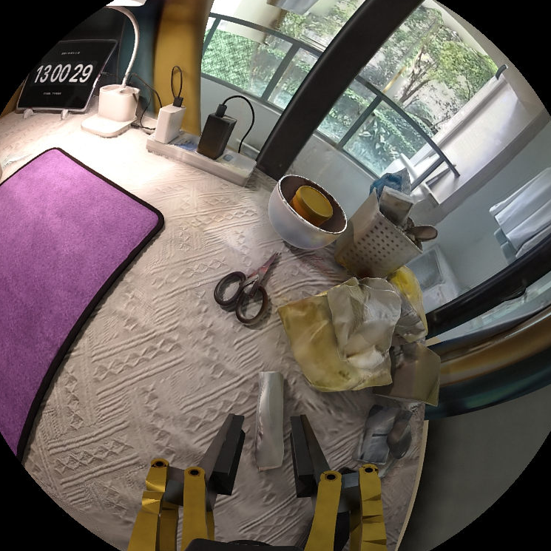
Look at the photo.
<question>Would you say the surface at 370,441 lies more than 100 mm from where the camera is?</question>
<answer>yes</answer>
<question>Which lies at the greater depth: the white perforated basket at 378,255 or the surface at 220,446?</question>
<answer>white perforated basket at 378,255</answer>
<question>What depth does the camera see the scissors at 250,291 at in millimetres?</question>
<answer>240</answer>
